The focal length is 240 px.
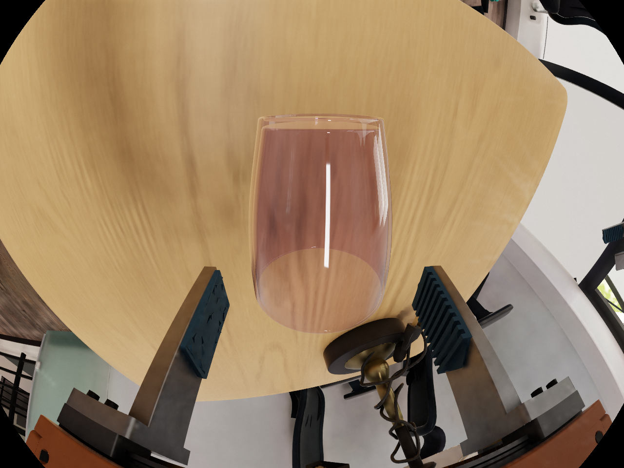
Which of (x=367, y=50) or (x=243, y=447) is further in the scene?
(x=243, y=447)

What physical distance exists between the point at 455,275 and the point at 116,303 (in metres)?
0.394

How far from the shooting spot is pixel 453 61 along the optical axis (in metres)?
0.113

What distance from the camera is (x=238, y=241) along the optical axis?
0.534 feet

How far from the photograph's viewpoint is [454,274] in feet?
0.939

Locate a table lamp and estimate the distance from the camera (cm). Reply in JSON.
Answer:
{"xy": [374, 344], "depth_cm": 28.6}

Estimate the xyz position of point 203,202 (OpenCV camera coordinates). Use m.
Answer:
(-0.066, -0.019, 0.137)

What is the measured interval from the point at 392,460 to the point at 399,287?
22.6 cm

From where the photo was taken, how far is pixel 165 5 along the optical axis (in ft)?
0.206

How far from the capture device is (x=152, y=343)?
0.218 m

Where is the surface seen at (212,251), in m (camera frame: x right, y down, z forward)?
(-0.070, 0.012, 0.162)

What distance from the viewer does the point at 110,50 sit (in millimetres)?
66

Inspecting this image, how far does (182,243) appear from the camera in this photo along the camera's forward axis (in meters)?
0.151

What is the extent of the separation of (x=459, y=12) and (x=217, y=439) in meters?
1.720

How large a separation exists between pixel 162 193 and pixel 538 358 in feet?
5.057

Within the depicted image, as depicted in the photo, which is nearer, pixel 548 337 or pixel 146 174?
pixel 146 174

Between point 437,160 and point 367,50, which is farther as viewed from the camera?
point 437,160

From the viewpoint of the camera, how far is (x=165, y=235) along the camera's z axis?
0.470ft

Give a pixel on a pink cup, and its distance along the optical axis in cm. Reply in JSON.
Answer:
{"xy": [296, 218], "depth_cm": 8.7}
